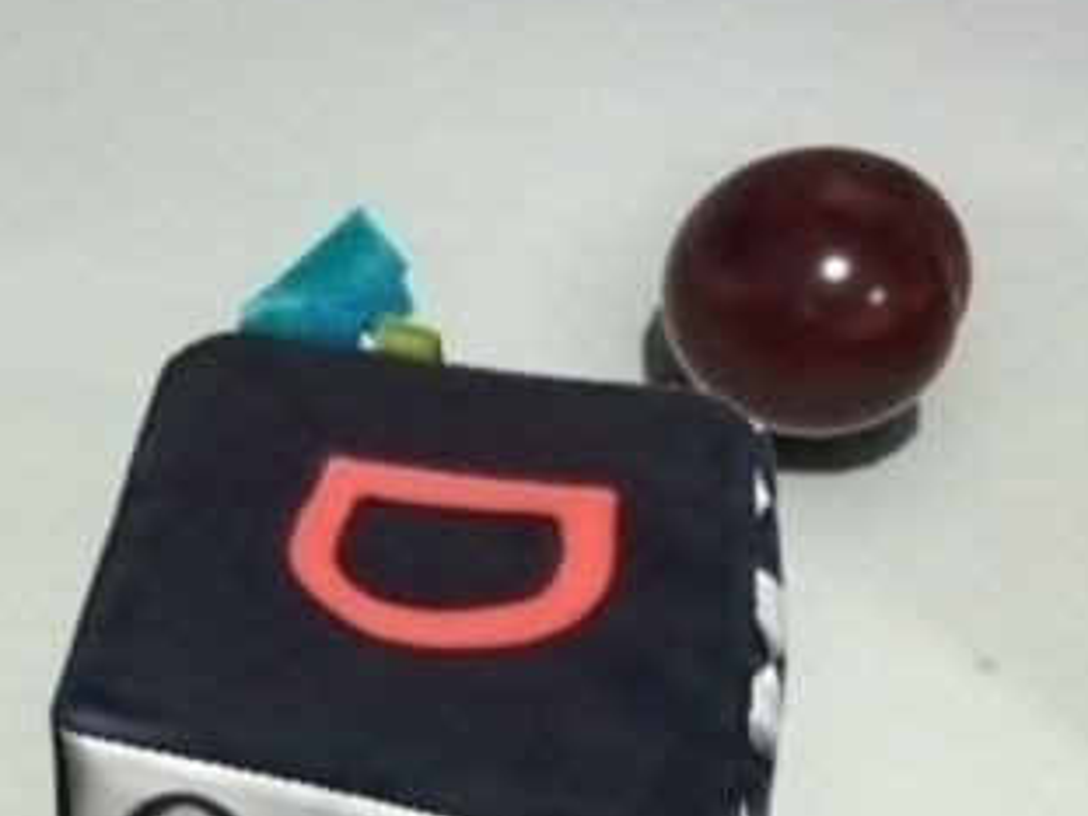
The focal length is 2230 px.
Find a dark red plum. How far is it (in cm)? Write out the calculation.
Position in the image: (816, 250)
Endpoints: (662, 290), (971, 290)
Size in the image = 971 - 662 = 309 px
True size ≈ 5.2 cm
Distance from the camera = focal length · true size / size in the image = 2230 · 5.2 / 309 = 37.5 cm
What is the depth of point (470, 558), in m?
0.270
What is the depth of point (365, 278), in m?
0.316
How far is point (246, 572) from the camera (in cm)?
26.7
